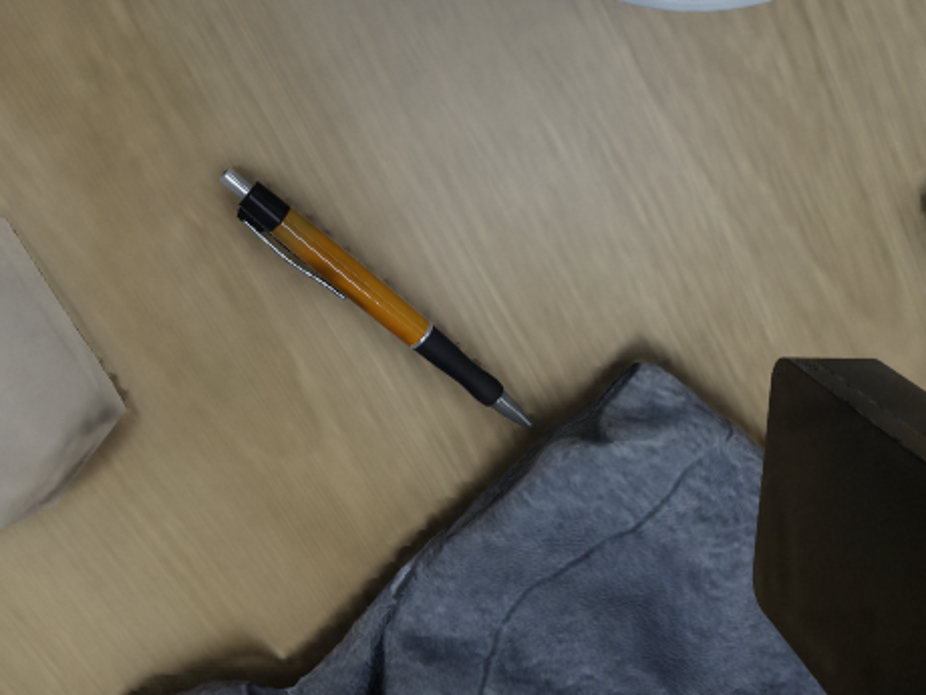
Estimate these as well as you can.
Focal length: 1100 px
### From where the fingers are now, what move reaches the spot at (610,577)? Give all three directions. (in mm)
Right 100 mm, down 147 mm, forward 247 mm.

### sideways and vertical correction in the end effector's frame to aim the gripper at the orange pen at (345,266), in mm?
Right 10 mm, down 44 mm.

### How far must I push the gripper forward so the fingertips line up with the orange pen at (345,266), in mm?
263 mm.

